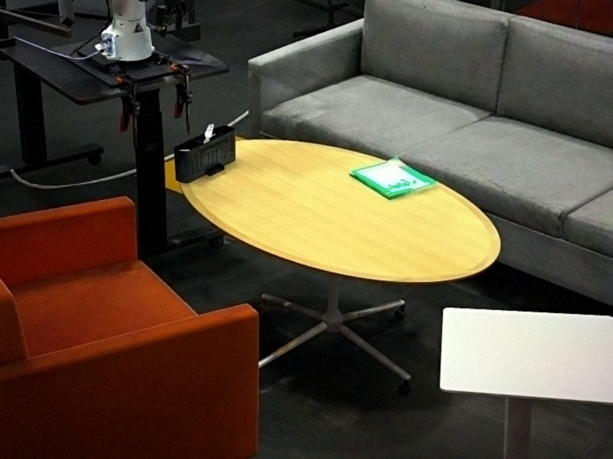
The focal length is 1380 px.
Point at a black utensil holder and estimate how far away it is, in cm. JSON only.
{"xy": [220, 153], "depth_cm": 454.7}
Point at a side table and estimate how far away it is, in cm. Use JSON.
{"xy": [496, 355], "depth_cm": 329.4}
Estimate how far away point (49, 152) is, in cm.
608.3
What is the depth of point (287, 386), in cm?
438.2
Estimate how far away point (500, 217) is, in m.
4.738
